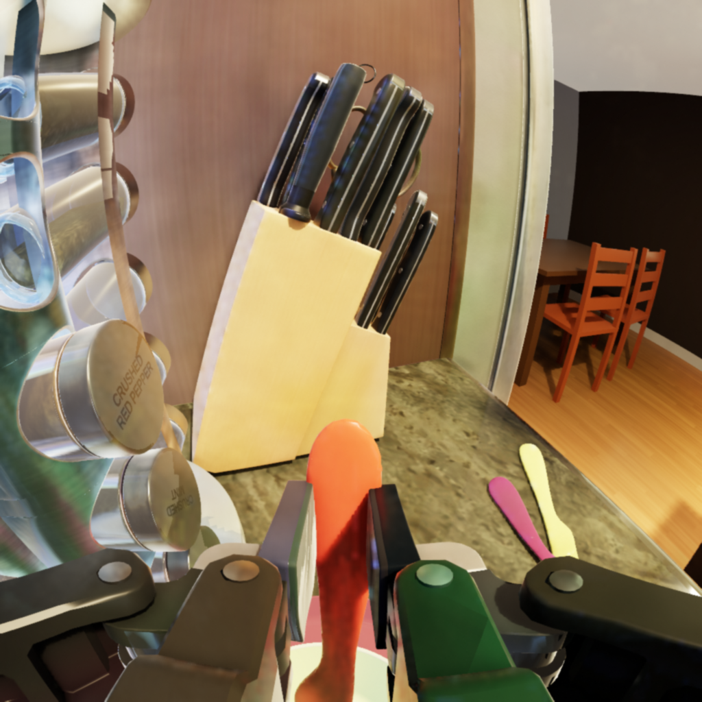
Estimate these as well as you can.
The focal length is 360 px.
depth reading for the steak knife at (392, 254)	26.0 cm
farther item, the surface at (164, 230) vs the wooden knife block at (280, 305)	the surface at (164, 230)
the purple spoon at (512, 513) observed depth	25.5 cm
depth at the kitchen knife at (337, 209)	22.9 cm
the surface at (203, 209) distance to camera	30.8 cm
true distance the purple spoon at (512, 513) to the surface at (203, 209)	38.5 cm
